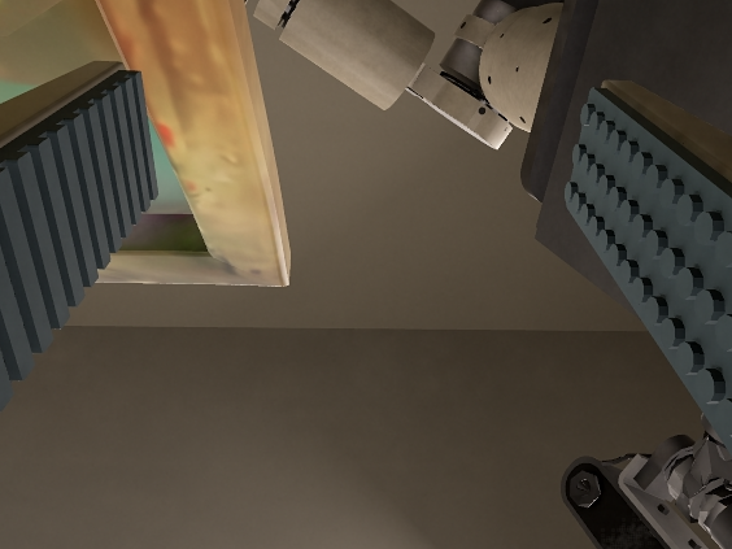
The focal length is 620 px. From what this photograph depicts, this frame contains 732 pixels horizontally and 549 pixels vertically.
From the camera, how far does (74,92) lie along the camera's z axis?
0.074m

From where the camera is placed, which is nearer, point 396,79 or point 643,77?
point 643,77

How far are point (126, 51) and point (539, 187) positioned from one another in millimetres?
351

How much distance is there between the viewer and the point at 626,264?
74 mm

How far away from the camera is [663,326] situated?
2.54 inches

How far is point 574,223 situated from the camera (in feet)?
1.343

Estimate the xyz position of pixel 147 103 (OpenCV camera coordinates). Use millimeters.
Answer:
(-70, -55, 198)

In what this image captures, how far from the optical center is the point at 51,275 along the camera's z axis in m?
0.064

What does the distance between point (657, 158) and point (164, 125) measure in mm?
175

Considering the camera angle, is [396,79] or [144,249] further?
[396,79]

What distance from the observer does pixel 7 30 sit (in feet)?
0.659

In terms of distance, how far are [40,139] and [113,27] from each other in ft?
0.417

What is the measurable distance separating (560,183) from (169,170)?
0.879ft

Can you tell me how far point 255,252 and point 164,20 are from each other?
14.0cm

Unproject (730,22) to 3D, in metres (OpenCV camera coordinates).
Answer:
(0.175, -0.121, 0.297)

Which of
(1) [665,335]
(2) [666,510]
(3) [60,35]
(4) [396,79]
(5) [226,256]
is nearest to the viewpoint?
(1) [665,335]

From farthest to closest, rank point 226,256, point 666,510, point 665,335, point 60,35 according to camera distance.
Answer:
point 666,510 → point 226,256 → point 60,35 → point 665,335

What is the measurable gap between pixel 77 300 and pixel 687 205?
0.065 m

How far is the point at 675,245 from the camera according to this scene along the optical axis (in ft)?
0.212

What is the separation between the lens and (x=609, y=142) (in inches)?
3.14

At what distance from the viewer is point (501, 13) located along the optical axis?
0.626 meters

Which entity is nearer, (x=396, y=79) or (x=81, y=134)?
(x=81, y=134)

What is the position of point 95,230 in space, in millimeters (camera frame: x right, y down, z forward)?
(-32, -5, 74)
